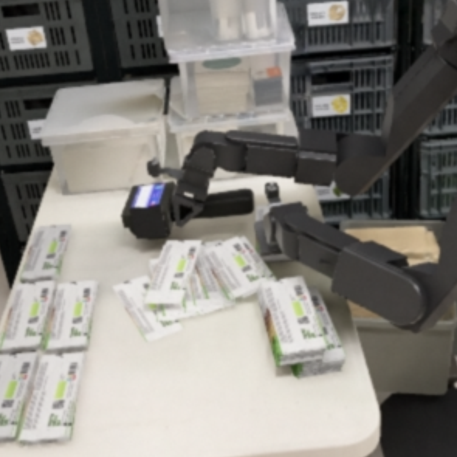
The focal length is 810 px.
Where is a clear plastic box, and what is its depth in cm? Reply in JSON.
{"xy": [202, 84], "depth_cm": 189.0}
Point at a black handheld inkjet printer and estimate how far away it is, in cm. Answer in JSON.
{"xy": [149, 203], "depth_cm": 174.0}
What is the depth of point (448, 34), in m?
1.452
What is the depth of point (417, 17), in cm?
230.4
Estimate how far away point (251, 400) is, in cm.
133.8
